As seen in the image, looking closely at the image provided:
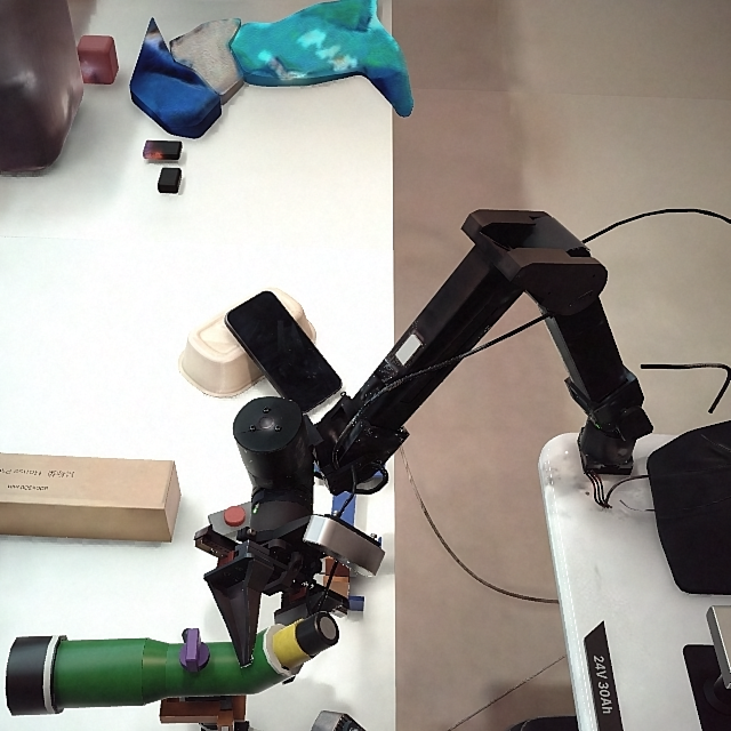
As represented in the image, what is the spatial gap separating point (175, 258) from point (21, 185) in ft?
1.03

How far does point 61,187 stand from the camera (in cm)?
150.9

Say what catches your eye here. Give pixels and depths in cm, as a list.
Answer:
- brown cardboard box [40, 499]: 101.6 cm
- scope [192, 674]: 76.1 cm
- black mat [683, 537]: 107.0 cm
- yellow eyepiece [296, 640]: 74.4 cm
- black phone [265, 331]: 121.2 cm

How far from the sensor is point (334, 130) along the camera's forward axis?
1.65m

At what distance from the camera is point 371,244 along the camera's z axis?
143.6 cm

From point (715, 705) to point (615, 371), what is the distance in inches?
13.48

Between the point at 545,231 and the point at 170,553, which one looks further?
the point at 170,553

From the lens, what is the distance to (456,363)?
85.9 centimetres

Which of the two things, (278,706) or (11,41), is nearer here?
(278,706)

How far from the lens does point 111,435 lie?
3.820 feet

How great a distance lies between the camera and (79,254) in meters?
1.40

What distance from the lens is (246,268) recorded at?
1387 millimetres

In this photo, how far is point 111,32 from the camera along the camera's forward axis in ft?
6.11

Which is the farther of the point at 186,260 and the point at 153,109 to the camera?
the point at 153,109

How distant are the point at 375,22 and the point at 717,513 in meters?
1.23

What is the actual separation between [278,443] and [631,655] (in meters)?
0.45

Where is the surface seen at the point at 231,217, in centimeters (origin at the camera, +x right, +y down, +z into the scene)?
(-20.6, -22.7, 147.1)

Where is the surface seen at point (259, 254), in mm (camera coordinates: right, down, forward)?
(-156, -164, 1412)
